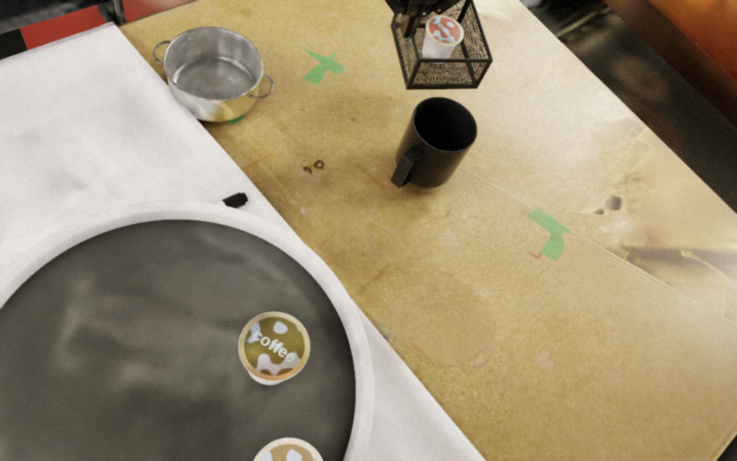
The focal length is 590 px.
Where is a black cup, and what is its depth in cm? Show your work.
Location: (454, 129)
Edges: (416, 190), (455, 100)
Size in the image = sqrt((455 - 416)^2 + (190 - 100)^2) = 98 px
Real size ≈ 12.2 cm
Distance from the camera = focal length * real size / size in the image = 590 * 12.2 / 98 = 73.4 cm
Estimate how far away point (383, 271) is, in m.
0.717
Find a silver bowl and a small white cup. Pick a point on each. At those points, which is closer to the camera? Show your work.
Silver bowl: at (229, 72), depth ≈ 80.3 cm
Small white cup: at (270, 351), depth ≈ 42.0 cm
Compare the depths: 42.0 < 80.3
Closer to the camera: small white cup
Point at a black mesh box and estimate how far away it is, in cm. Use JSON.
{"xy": [473, 78], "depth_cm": 79.2}
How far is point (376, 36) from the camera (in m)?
0.898
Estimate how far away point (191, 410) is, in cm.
43.2
